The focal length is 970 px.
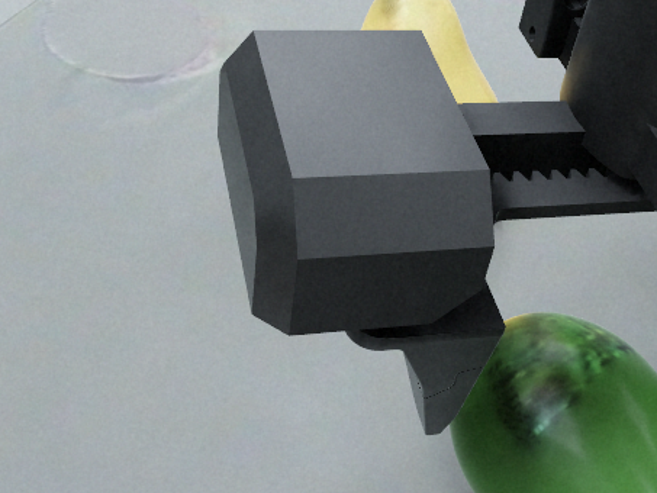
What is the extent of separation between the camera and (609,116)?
0.175 m

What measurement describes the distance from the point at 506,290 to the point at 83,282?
169 mm

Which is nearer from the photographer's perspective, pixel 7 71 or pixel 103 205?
pixel 103 205

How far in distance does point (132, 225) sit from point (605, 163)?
28.1 cm

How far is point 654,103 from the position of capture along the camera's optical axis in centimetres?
16.6

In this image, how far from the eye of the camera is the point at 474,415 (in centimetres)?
25.2

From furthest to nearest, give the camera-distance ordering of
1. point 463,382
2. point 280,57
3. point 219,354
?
point 219,354
point 463,382
point 280,57

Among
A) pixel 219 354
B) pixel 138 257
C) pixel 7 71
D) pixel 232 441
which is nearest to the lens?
pixel 232 441

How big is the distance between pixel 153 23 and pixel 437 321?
18.21 inches

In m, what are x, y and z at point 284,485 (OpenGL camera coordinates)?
(-0.013, -0.073, -0.302)

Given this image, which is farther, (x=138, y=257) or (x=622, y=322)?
(x=138, y=257)

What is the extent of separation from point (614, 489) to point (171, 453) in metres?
0.149

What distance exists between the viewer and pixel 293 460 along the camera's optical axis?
309 millimetres

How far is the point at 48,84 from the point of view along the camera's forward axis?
1.792 ft

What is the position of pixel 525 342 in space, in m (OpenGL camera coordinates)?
(0.052, -0.025, -0.253)

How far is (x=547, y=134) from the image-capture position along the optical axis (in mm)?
181

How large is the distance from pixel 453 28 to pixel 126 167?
181mm

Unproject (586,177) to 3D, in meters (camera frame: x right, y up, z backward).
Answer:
(0.050, 0.013, -0.186)

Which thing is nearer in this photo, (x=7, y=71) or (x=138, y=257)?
(x=138, y=257)

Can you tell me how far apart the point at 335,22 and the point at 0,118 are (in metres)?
0.193

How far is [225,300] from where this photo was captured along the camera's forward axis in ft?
1.235

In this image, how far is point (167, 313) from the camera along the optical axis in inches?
14.75

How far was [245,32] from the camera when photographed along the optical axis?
57.1cm
